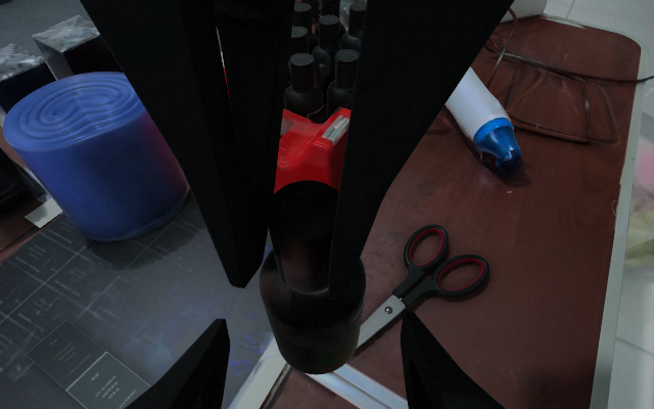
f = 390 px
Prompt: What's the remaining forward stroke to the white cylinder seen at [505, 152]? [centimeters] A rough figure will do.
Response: Close to 23 cm.

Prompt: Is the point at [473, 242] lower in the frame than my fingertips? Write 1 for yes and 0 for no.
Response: 0.

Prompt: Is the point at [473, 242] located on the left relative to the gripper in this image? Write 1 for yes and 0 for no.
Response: 0

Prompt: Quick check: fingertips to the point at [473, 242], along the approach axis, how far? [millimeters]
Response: Around 159 mm to go.

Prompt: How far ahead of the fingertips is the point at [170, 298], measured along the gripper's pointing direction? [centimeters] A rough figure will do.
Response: I'd say 11 cm.

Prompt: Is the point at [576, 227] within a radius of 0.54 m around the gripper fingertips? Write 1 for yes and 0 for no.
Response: 1

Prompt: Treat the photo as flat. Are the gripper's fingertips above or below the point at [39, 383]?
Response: In the photo, the gripper's fingertips are above the point at [39, 383].

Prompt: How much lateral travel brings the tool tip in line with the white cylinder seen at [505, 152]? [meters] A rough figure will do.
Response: Around 0.16 m right.

